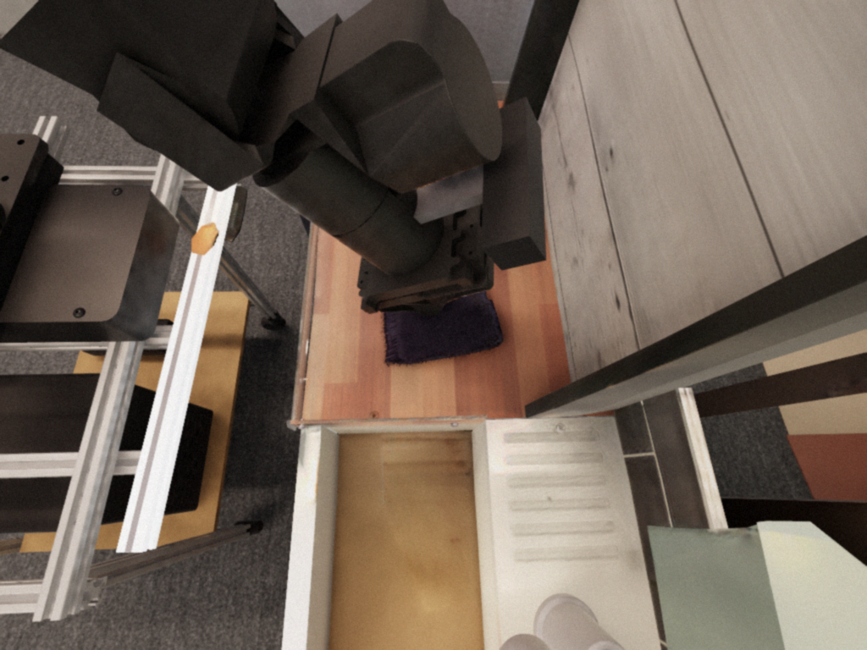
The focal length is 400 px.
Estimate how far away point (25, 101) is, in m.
1.13
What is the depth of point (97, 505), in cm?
32.9
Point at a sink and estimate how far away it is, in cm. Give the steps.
Pixel: (384, 525)
Opposite edges: (334, 539), (477, 539)
Apparent size = 477 - 334 = 143 px
Physical size: about 14.5 cm
Distance = focal length * physical size / apparent size = 400 * 14.5 / 143 = 40.6 cm
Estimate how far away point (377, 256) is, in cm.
24.6
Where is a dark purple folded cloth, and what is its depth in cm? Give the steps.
Pixel: (477, 332)
Opposite edges: (384, 343), (498, 319)
Apparent size = sqrt((498 - 384)^2 + (343 - 319)^2) = 116 px
Physical size: about 11.0 cm
Distance = focal length * physical size / apparent size = 400 * 11.0 / 116 = 37.9 cm
